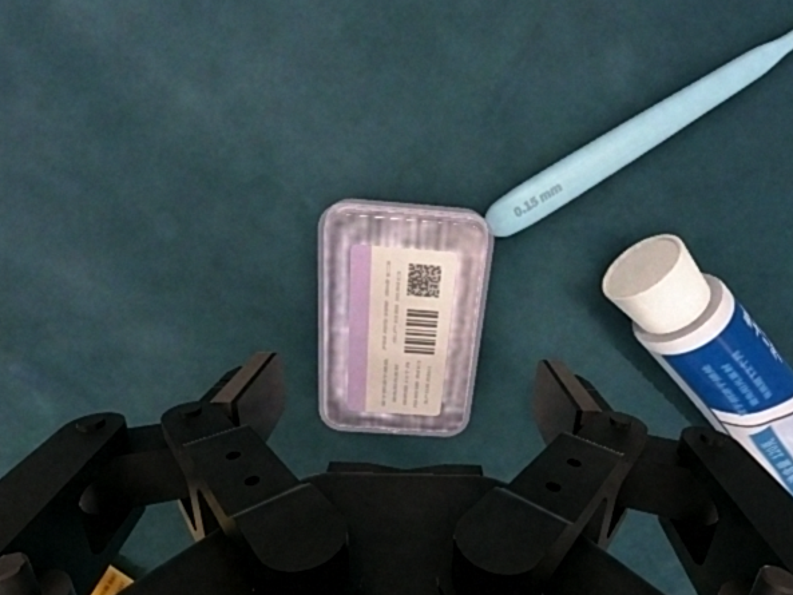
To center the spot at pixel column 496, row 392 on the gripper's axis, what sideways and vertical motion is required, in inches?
1.6 inches to the right; 1.3 inches down
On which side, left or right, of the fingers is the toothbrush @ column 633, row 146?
right
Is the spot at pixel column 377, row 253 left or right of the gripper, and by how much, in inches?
0.5 inches to the left
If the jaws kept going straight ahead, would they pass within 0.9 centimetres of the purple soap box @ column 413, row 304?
no
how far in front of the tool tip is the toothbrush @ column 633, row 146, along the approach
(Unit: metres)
0.040 metres
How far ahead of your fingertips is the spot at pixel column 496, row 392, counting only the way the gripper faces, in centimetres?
4.9 centimetres
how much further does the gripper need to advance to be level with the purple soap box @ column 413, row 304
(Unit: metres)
0.022 metres
